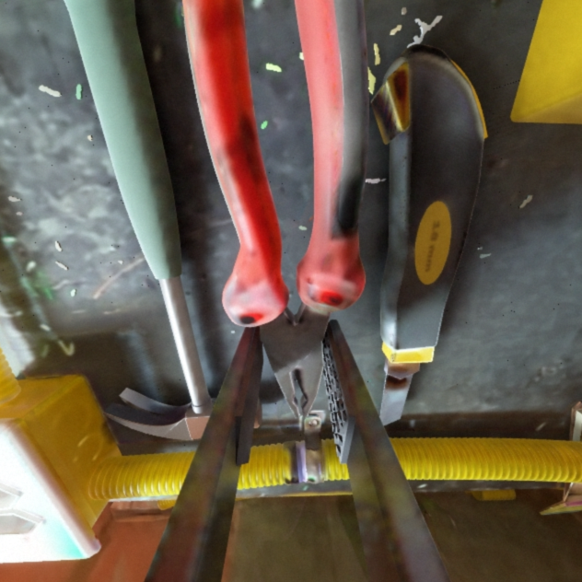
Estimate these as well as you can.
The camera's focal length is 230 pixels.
From the camera's viewpoint, the farther of pixel (52, 99) and the yellow conduit seen at (108, 475) is the yellow conduit seen at (108, 475).
From the camera's viewpoint, the farther of the metal clamp seen at (313, 456) and the red handled pliers seen at (339, 273) is the metal clamp.
From the camera's viewpoint, the farther of pixel (505, 336) and pixel (75, 10) is pixel (505, 336).
From the camera's viewpoint, the farther of pixel (102, 425) and pixel (18, 179) is pixel (102, 425).
From the camera's viewpoint, the farther of pixel (256, 525) and pixel (276, 177) is pixel (256, 525).
The real-world distance between the yellow conduit seen at (108, 475) and the red handled pliers seen at (339, 273) is approximately 0.21 m.
The 3D distance between the metal clamp seen at (313, 456) and pixel (75, 10) comes to 0.25 m.
